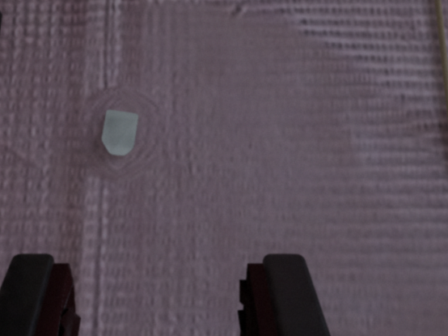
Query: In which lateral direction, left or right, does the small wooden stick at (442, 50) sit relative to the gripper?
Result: right
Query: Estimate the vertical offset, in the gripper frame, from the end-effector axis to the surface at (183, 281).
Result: 51 millimeters down
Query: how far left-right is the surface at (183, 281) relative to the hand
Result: 5 millimeters to the right
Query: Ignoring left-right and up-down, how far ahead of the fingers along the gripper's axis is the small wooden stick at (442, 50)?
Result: 100 millimeters
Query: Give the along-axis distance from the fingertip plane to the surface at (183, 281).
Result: 62 millimeters
